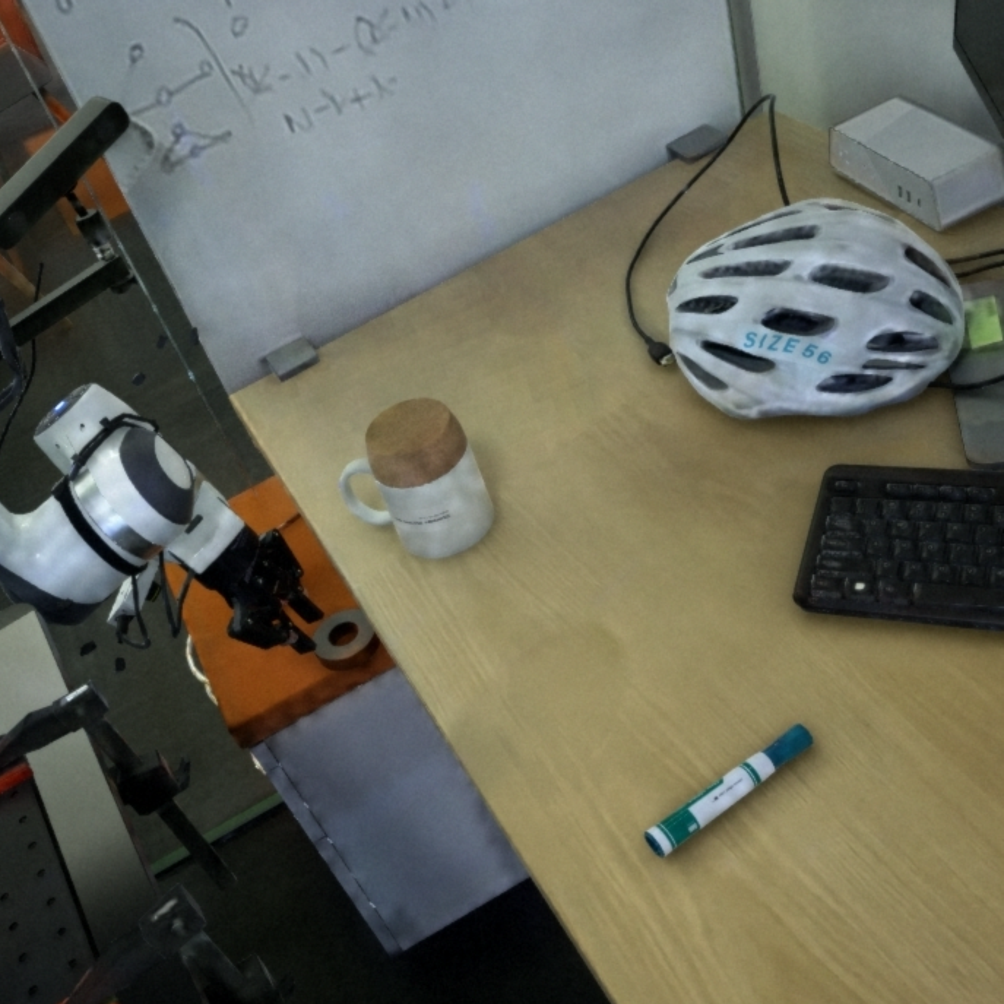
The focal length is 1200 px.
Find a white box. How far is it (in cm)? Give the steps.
Pixel: (921, 170)
Edges: (894, 205), (941, 112)
Size in pixels = sqrt((941 - 894)^2 + (205 - 112)^2) = 104 px
Physical size: about 10.3 cm
Depth = focal length * physical size / size in pixels = 1200 * 10.3 / 104 = 118.8 cm
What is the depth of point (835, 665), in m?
0.844
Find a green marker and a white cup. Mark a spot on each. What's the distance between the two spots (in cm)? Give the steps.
Green marker: pixel (753, 767), depth: about 78.6 cm
White cup: pixel (417, 477), depth: about 98.6 cm
Offset across the image: about 30.3 cm
Depth offset = 98.6 - 78.6 = 20.0 cm
Straight-line distance = sqrt(offset across the image^2 + depth offset^2) = sqrt(30.3^2 + 20.0^2) = 36.3 cm
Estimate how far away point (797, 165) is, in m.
1.332
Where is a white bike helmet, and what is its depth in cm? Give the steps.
Pixel: (874, 322)
Edges: (669, 311), (962, 303)
Size in pixels = sqrt((962 - 669)^2 + (311 - 303)^2) = 293 px
Physical size: about 23.9 cm
Depth = focal length * physical size / size in pixels = 1200 * 23.9 / 293 = 97.9 cm
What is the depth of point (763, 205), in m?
1.296
